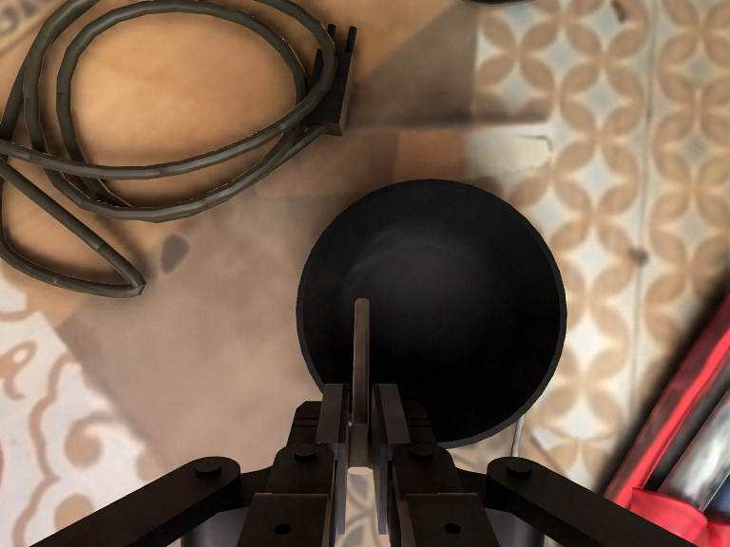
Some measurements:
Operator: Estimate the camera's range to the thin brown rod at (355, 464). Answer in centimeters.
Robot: It's roughly 15 cm from the lens.
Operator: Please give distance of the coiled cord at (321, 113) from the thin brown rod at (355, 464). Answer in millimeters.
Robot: Best guess: 155 mm.
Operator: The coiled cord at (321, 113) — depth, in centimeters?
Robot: Maybe 24 cm.
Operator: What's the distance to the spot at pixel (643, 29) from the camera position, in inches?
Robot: 10 in from the camera.
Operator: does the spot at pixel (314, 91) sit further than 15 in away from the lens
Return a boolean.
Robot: false
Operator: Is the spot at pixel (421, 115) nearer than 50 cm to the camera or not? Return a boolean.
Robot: true
